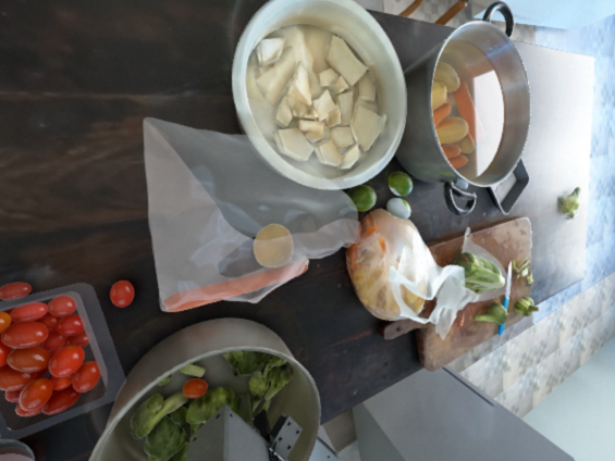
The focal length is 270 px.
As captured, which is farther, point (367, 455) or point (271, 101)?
point (367, 455)

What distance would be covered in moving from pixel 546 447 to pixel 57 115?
163.4cm

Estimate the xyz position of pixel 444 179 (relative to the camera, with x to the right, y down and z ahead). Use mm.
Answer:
(242, -89, 429)

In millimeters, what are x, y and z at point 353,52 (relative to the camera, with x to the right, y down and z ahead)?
(70, -254, 361)

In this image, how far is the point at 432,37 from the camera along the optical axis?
46.1 cm

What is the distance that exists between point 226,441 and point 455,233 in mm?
535

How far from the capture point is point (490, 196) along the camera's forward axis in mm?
573

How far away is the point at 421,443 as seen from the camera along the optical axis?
107.2cm

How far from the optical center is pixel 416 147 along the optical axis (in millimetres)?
403

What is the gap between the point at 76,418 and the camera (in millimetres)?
374

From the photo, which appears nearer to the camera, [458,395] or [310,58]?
[310,58]

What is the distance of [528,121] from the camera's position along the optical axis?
42.7cm

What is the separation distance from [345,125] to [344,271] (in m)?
0.245

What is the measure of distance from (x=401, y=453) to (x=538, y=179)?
1.123m

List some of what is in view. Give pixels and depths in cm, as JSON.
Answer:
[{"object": "clear bag", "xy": [220, 202], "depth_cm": 36.5}, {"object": "white food chunk", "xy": [268, 52], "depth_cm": 31.2}, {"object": "red cherry tomato", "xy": [36, 334], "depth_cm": 31.0}]

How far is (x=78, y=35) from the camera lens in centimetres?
31.2

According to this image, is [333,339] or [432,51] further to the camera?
[333,339]

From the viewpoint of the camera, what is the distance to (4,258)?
1.070ft
